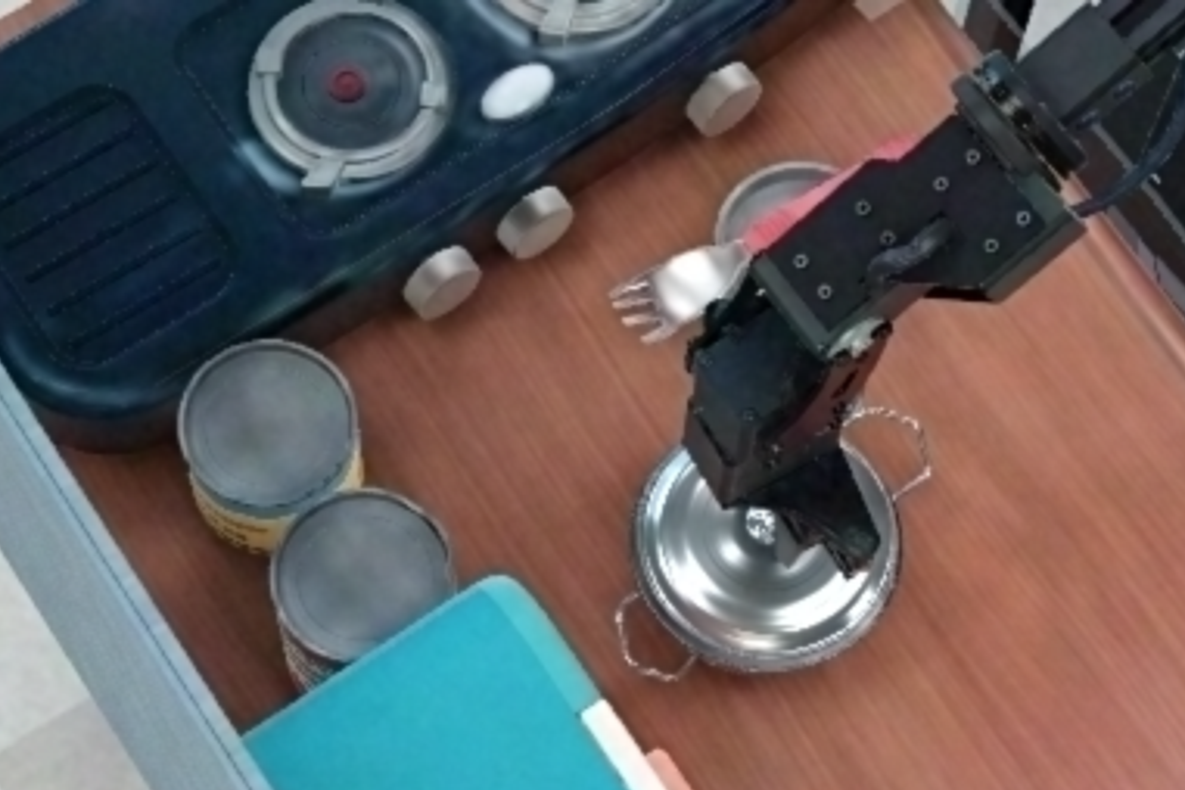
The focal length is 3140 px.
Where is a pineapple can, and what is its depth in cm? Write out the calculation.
Location: (234, 446)
Endpoints: (194, 494), (344, 376)
Size in the image = √((344 − 194)² + (494 − 376)²) = 191 px
Actual size ≈ 6.9 cm
Depth = focal length × actual size / size in the image = 3140 × 6.9 / 191 = 113.4 cm
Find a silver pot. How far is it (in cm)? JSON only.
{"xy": [785, 664], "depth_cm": 112.4}
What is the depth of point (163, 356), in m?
1.152
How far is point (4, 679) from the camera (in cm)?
187.7
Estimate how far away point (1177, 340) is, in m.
1.198
